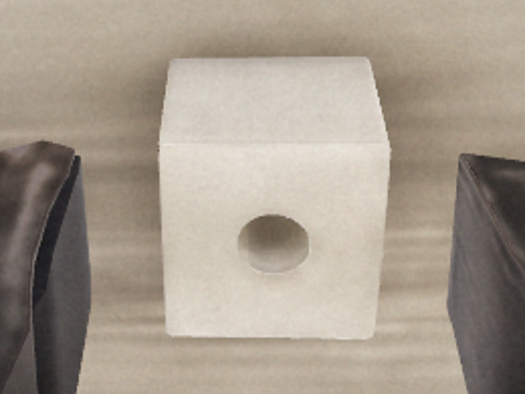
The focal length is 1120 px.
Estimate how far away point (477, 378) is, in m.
0.132
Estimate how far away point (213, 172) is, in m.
0.141
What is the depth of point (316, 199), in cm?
14.2
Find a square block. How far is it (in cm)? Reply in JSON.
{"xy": [285, 259], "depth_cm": 15.1}
